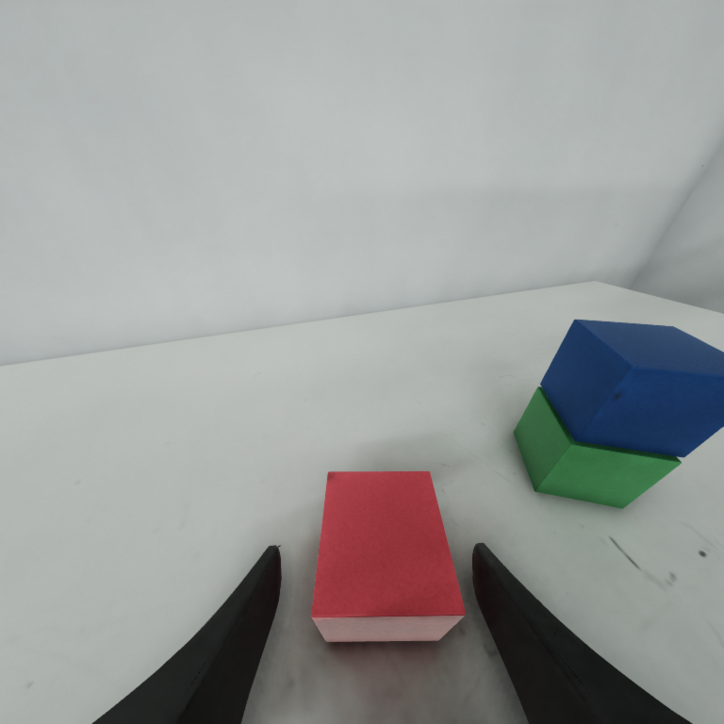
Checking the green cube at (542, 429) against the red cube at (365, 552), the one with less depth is the red cube.
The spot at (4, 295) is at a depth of 253 mm.
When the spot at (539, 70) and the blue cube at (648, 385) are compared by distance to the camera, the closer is the blue cube at (648, 385).
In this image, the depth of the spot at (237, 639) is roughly 77 mm.
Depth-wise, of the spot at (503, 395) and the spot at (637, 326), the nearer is the spot at (637, 326).
